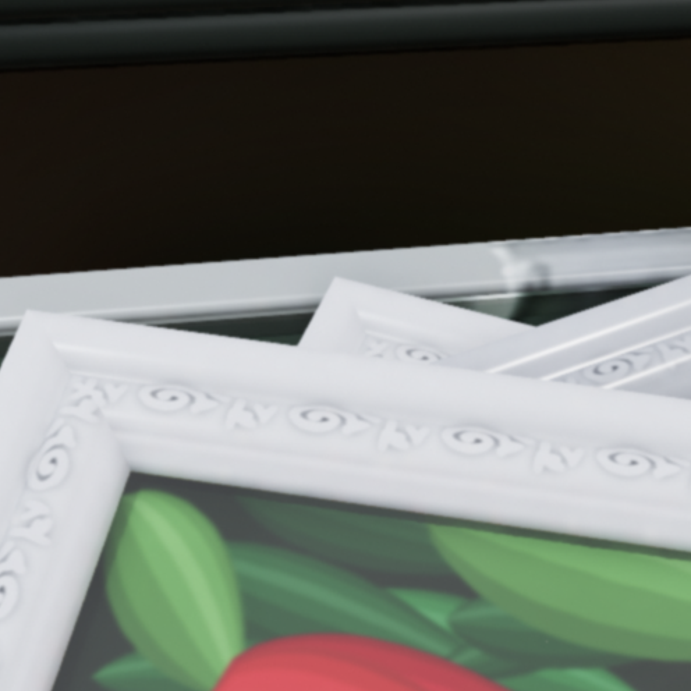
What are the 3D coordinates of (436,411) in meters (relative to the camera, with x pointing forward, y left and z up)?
(0.334, -0.018, -0.013)

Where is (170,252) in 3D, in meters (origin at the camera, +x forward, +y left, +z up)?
(2.003, 0.209, 0.111)

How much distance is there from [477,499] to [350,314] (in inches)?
3.61

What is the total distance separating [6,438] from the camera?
326 mm

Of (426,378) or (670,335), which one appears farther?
(670,335)

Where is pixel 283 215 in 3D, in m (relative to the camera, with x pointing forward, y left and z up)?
(2.044, 0.076, 0.160)

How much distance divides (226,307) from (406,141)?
172.4cm

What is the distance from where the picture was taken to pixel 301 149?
2128 mm

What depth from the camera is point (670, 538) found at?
0.320m

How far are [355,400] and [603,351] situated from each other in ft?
0.230

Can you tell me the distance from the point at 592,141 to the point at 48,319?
6.023 ft

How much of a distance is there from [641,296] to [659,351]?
0.016 metres

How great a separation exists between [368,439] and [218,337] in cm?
4.0

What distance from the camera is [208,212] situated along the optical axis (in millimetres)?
2051

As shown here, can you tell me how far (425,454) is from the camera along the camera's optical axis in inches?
12.86

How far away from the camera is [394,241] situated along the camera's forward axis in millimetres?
2007

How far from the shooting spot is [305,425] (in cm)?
33.1

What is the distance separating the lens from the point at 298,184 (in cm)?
208.2

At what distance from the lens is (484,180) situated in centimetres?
207.9
